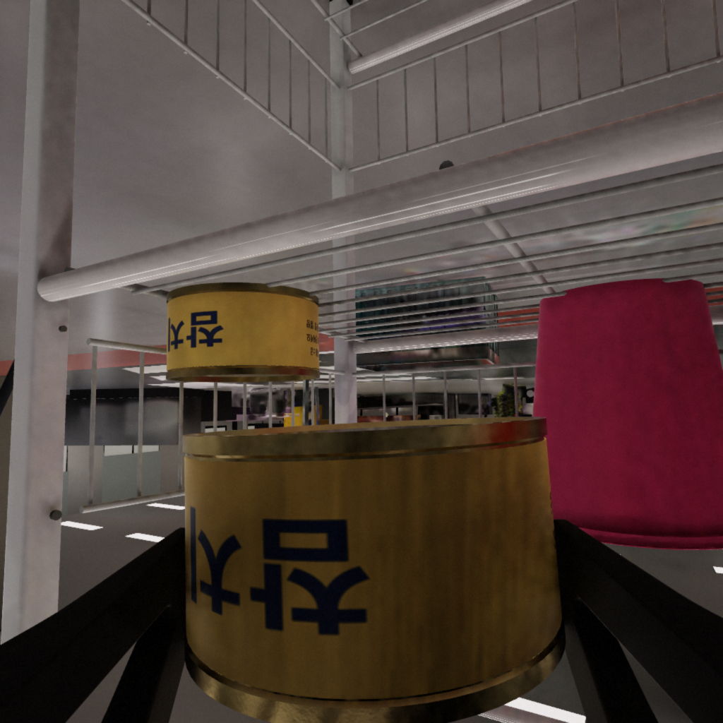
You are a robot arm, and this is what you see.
how much further is pixel x=538, y=87 than the yellow tin at x=428, y=616 from the cam
In inches, please. Digits only.
=> 11.4
how much further is pixel x=347, y=301 than pixel x=582, y=144 from the cam
In inches, please. Digits only.
=> 6.1
how much further is pixel x=387, y=3 than the white wire rack at x=322, y=223 from the cam
In inches, please. Digits only.
=> 13.3
how much further is pixel x=173, y=149 than pixel x=104, y=43 from the cam
In inches, please. Digits only.
=> 8.3
Report the point-to-point distance between the white wire rack at x=322, y=223 and the yellow tin at x=428, y=616. In inches, please. Digits only.
=> 3.8
Say whether pixel x=268, y=347 is located less than 17 in from the camera that shot this. Write 1 for yes and 0 for no.
=> 1
